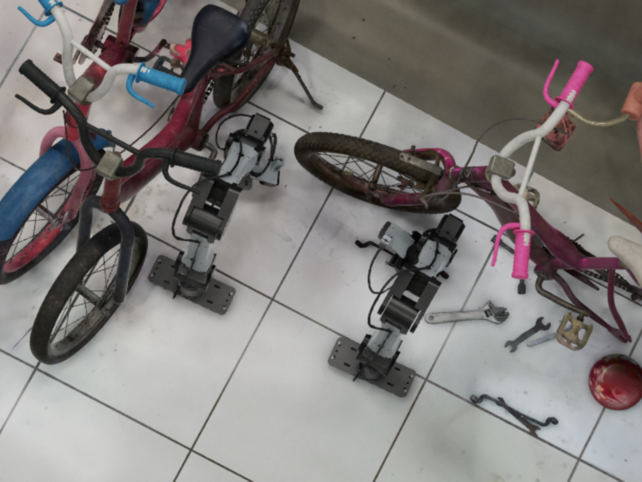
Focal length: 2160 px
[INFO] camera range to the pink bicycle at (67, 215): 4.81 m
[INFO] the dark red bicycle at (230, 38) ↔ the pink bicycle at (67, 215) distance: 0.55 m
[INFO] range to the dark red bicycle at (230, 38): 4.67 m
[INFO] point (155, 238) to point (46, 189) straight line: 0.46 m
